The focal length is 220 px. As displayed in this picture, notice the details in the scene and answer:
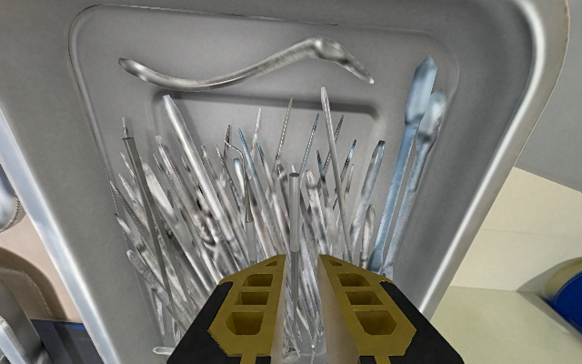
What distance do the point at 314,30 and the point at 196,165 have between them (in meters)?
0.08

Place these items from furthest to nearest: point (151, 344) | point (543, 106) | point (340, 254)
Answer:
1. point (151, 344)
2. point (340, 254)
3. point (543, 106)

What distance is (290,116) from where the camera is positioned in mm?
108

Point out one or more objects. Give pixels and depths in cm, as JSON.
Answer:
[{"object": "thin steel instrument", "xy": [193, 231], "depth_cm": 12.6}, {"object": "pale blue instrument", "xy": [427, 137], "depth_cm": 10.6}, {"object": "metal instrument", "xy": [365, 239], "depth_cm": 13.6}]

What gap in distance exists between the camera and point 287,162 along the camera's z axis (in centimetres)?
11.9

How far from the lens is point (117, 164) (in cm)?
11.9

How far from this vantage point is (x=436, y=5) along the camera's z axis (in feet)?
0.26

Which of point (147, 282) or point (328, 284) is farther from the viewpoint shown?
point (147, 282)

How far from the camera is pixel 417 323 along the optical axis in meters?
0.07

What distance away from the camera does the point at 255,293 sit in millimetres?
82

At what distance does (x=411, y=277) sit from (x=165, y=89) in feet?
0.57

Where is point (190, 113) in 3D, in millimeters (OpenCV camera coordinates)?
(-50, -34, 108)

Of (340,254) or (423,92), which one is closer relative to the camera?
(423,92)

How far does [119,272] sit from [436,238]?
0.19m

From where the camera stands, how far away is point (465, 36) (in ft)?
0.29

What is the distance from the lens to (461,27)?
8.6 cm

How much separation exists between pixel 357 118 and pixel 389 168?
0.04m

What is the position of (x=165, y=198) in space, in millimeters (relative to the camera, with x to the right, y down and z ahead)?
(-69, 9, 119)
